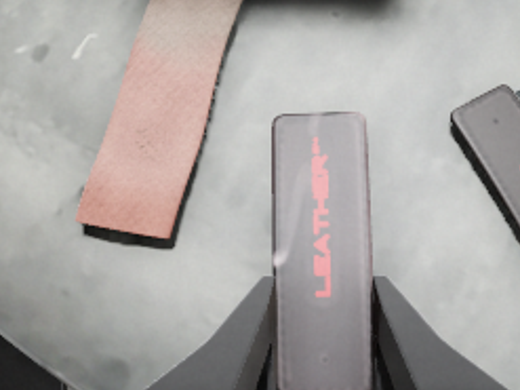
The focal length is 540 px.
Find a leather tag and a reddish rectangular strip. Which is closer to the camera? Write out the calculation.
Leather tag: at (302, 251), depth ≈ 11.9 cm
Reddish rectangular strip: at (180, 17), depth ≈ 14.3 cm
Compare the depths: 11.9 < 14.3
Closer to the camera: leather tag
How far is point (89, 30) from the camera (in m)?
0.151
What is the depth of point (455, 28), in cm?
15.1
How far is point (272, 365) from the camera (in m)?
0.106
